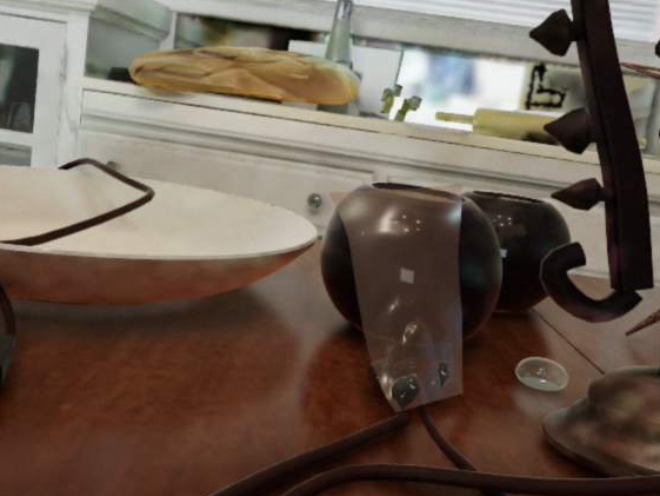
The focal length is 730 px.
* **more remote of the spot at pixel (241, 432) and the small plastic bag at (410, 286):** the small plastic bag at (410, 286)
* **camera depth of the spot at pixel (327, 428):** 20.3 centimetres
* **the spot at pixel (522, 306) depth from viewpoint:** 36.1 centimetres
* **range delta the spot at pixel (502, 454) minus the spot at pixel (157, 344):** -4.7 centimetres
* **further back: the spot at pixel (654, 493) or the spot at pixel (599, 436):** the spot at pixel (599, 436)
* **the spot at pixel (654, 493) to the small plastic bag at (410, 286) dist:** 9.8 centimetres
